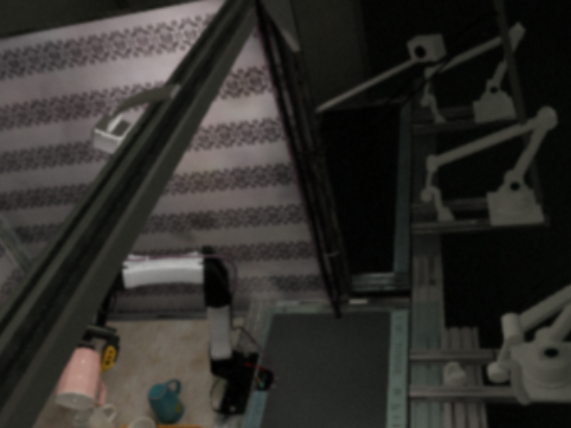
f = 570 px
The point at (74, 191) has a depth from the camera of 166 cm.
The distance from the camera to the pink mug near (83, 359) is 121 cm.
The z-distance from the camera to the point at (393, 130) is 247 cm.
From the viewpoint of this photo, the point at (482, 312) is 256 cm away.
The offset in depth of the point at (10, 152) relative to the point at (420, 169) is -59 cm.
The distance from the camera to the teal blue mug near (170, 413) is 149 cm.
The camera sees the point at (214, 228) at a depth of 166 cm.
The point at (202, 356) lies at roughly 169 cm from the camera.
